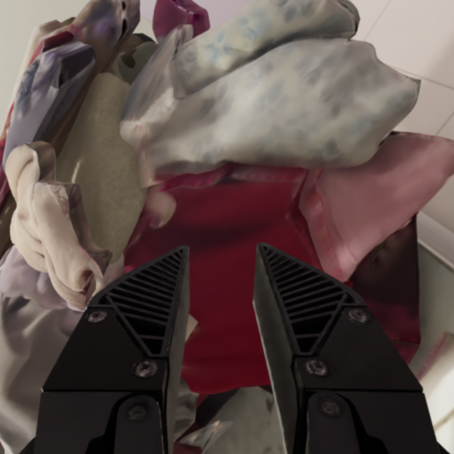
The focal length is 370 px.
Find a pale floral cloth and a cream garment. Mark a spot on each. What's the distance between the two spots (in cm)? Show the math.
Pale floral cloth: at (333, 105), depth ≈ 24.5 cm
Cream garment: at (41, 209), depth ≈ 21.8 cm
Difference in the image plane ≈ 19.2 cm
Depth difference = 24.5 - 21.8 = 2.7 cm
Distance = √(difference in the image plane² + depth difference²) = √(19.2² + 2.7²) = 19.4 cm
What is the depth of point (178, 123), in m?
0.27
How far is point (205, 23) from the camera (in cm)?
38.4
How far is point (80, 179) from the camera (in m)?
0.29
